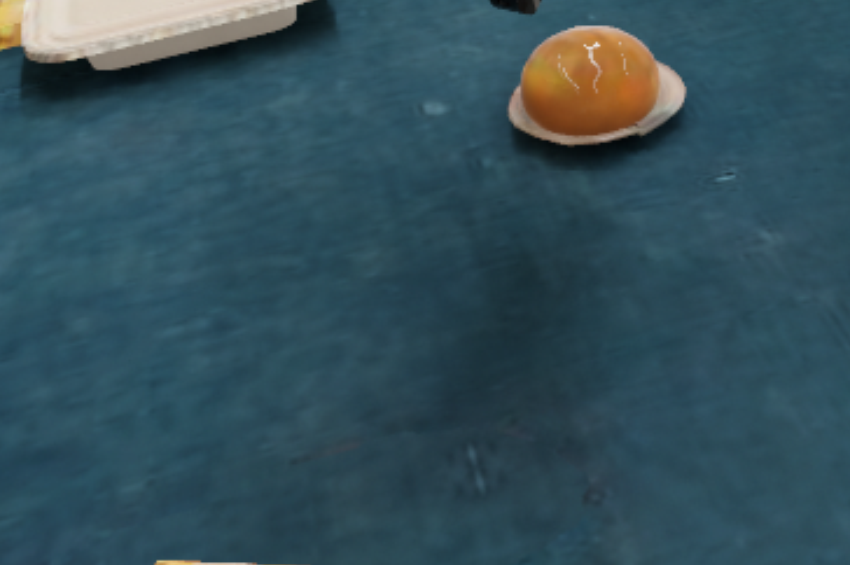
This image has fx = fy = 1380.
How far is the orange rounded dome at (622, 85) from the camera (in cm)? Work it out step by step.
True size ≈ 8.5 cm
Opposite edges: (521, 85), (684, 85)
Size in the image = 684 − 521 = 163 px
Distance = focal length × true size ÷ size in the image = 1380 × 8.5 ÷ 163 = 72.0 cm
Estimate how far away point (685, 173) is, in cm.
65.8
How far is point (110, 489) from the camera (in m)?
0.52
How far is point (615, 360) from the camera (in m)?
0.55
